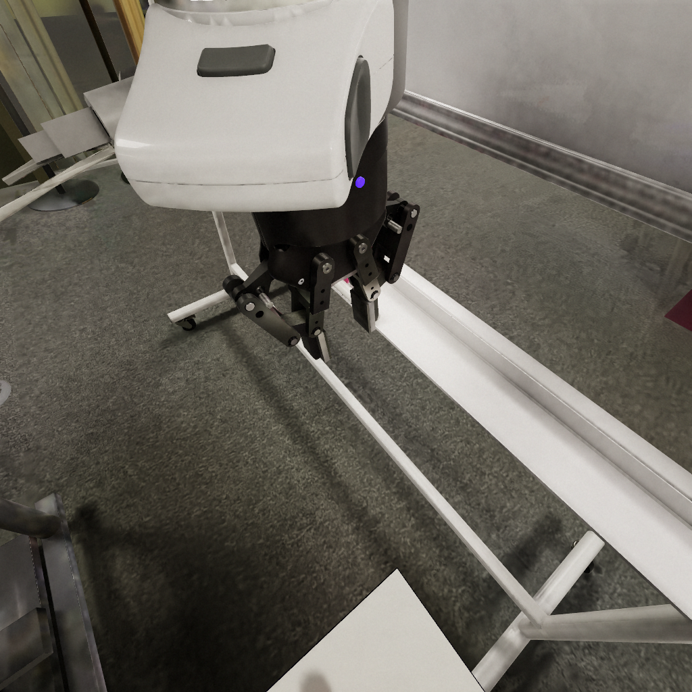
**Question:** Can you tell how far point (392, 414) is from the camera in cm?
**Answer:** 110.3 cm.

**Question:** camera to point (278, 286) distance pls
In cm, please.
**Answer:** 148.6 cm.

**Question:** Estimate the real-world distance between point (278, 286) and point (329, 499). In cm, please.
**Answer:** 89.4 cm.

**Question:** What's the camera depth reading for point (492, 583) in cm?
**Answer:** 82.2 cm.

**Question:** Between point (226, 45) and point (101, 365), which is nearer the lens?
**Answer:** Point (226, 45).

**Question:** What's the range from the camera to point (329, 499) in cm?
**Answer:** 93.7 cm.

**Question:** what is distance of point (196, 461) to the camera
In cm, please.
**Answer:** 99.6 cm.

**Question:** How far do you reckon point (226, 45) is from point (392, 414) in cm?
**Answer:** 106.5 cm.

